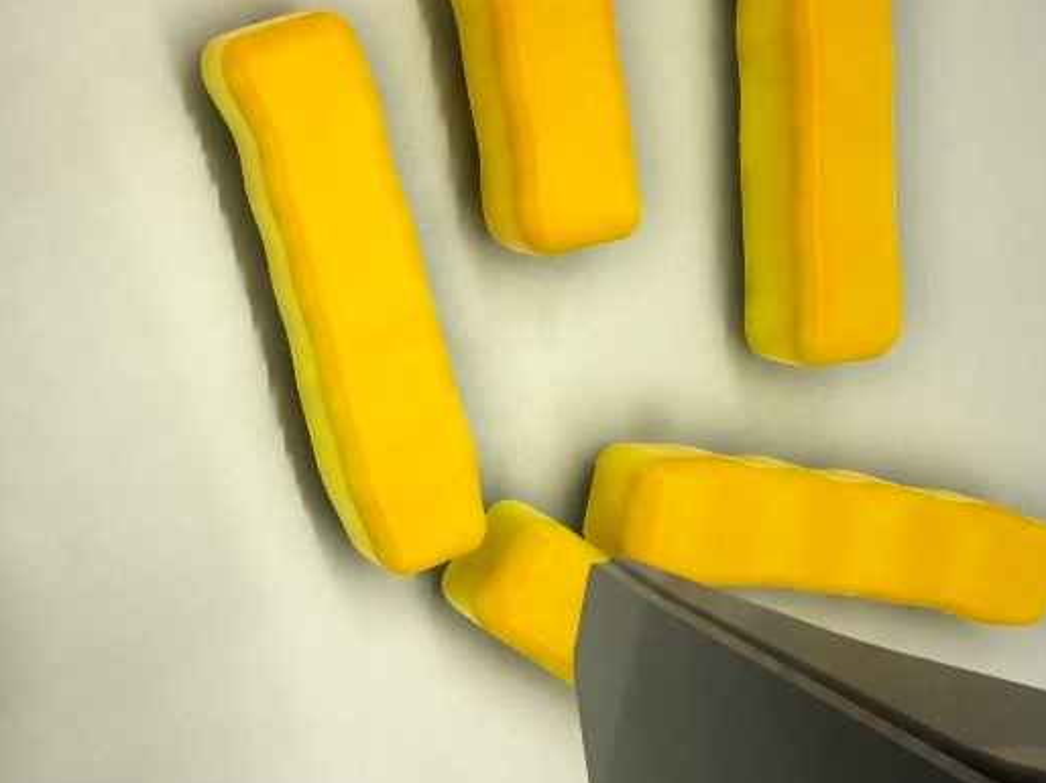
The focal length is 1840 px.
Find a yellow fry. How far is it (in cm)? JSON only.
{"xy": [790, 100], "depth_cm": 17.6}
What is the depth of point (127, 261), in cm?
17.3
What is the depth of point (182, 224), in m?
0.173
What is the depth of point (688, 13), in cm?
18.3
